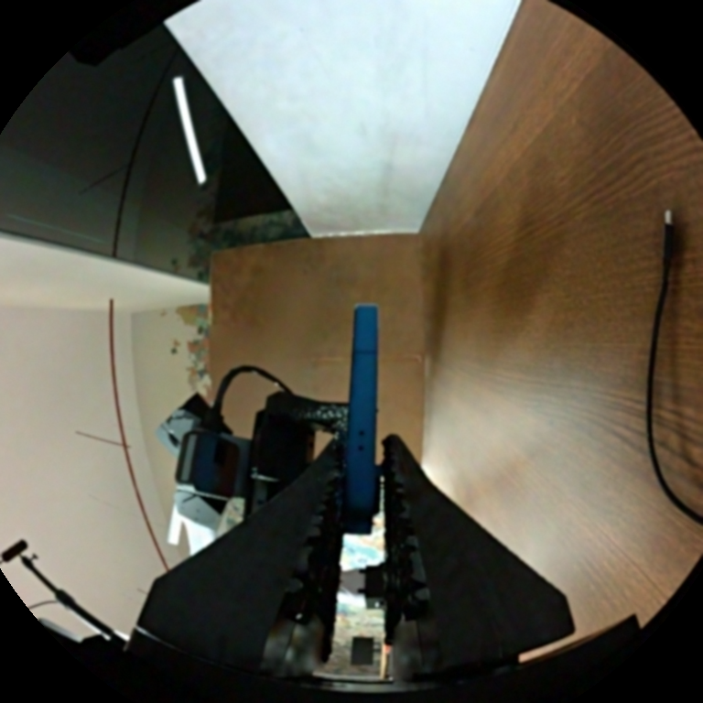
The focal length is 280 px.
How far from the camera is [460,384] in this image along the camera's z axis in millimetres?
515

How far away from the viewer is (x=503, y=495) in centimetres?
29.9

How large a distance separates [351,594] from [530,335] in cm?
44.4

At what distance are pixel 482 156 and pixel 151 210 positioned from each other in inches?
33.35

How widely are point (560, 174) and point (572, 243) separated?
0.063m

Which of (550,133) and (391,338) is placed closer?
(550,133)

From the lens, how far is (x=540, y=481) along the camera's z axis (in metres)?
0.221

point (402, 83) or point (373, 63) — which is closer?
point (373, 63)

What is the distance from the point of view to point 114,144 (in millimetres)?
303

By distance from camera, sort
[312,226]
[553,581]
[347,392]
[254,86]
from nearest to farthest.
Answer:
[553,581] → [254,86] → [312,226] → [347,392]

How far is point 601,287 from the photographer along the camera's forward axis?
0.476ft

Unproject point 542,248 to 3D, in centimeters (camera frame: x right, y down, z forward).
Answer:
(18.4, -9.9, 21.9)

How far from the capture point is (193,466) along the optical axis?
5.68 inches

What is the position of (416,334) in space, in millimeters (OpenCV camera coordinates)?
(207, -54, 886)

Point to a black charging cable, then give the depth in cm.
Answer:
(661, 297), 8.5 cm

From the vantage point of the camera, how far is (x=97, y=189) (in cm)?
42.0

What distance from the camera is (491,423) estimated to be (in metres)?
0.365

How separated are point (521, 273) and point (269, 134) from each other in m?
0.431

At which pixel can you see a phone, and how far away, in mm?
[363, 367], 81 mm
